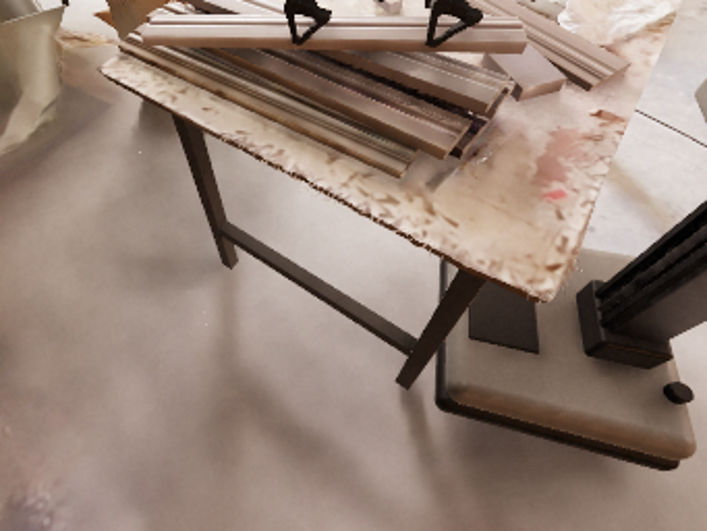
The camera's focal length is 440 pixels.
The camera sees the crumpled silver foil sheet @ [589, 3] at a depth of 0.81 metres.
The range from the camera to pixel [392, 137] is 0.62 metres.
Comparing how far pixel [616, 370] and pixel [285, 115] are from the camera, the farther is pixel [616, 370].
